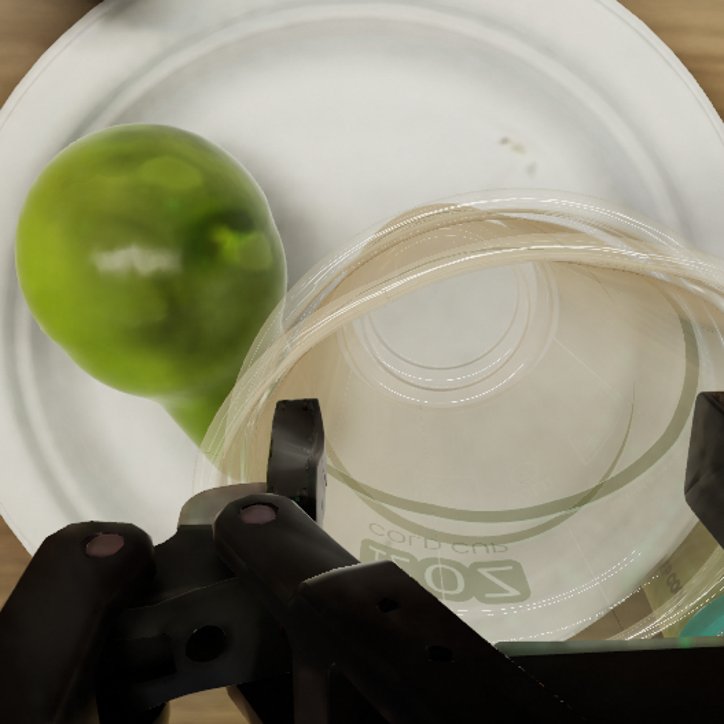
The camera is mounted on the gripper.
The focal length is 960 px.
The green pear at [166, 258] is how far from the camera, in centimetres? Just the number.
20.2
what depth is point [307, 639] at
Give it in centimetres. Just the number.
9.9
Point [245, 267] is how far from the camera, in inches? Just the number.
8.4
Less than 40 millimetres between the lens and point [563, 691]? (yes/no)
no
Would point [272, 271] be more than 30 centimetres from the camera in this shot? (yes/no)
no
